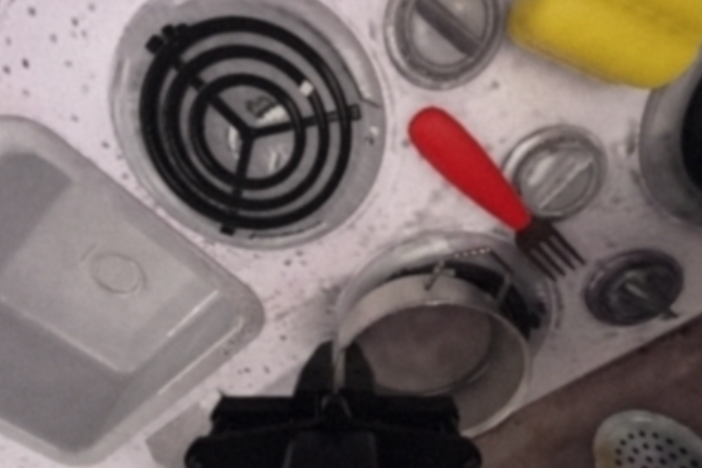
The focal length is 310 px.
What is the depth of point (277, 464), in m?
0.108
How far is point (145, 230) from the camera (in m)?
0.176
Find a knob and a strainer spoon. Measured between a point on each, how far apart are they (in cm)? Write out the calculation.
Knob: at (616, 282), depth ~ 18.2 cm
Strainer spoon: at (669, 456), depth ~ 15.6 cm
Gap in the image plane ~ 8.1 cm
Depth gap = 18.2 - 15.6 = 2.6 cm
Total distance = sqrt(gap in the image plane**2 + depth gap**2) = sqrt(8.1**2 + 2.6**2) = 8.5 cm
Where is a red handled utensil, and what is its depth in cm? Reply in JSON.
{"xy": [459, 148], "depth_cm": 14.8}
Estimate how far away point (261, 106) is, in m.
0.153
